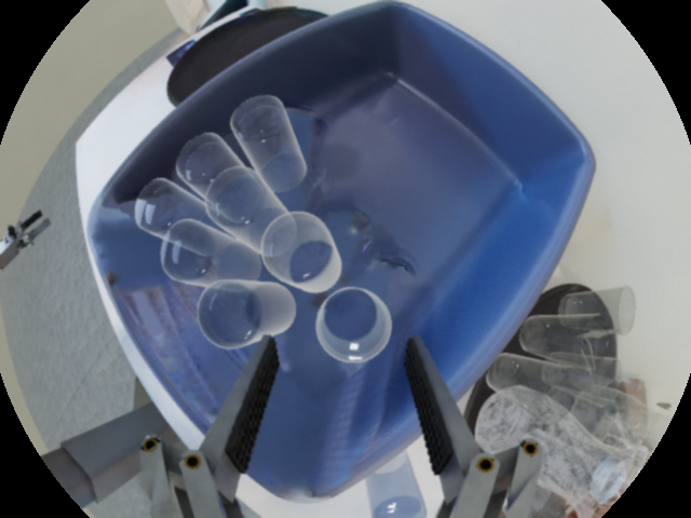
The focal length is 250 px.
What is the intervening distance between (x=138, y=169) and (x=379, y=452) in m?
0.344

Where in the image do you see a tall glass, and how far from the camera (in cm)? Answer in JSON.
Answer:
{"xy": [531, 389], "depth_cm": 17.5}

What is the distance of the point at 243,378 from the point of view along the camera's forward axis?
96mm

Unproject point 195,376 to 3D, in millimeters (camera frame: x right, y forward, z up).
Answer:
(-128, 172, -100)

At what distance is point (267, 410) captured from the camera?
203mm

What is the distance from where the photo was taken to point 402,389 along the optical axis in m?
0.189

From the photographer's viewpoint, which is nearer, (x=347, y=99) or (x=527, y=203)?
(x=527, y=203)

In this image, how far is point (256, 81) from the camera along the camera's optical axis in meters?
0.221

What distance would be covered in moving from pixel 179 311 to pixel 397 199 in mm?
286

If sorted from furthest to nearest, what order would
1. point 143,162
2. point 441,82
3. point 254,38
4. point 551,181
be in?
point 254,38
point 441,82
point 551,181
point 143,162

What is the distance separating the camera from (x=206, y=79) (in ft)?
1.148

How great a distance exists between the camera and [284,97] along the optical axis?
0.264 meters

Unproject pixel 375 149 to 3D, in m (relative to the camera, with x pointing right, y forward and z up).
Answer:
(0.041, 0.322, 0.151)

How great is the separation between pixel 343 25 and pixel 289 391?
0.452m

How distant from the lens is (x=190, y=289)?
0.809ft

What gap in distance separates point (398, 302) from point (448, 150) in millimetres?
231

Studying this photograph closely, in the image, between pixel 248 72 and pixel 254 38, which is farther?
pixel 254 38

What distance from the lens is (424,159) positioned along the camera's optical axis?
1.050 feet
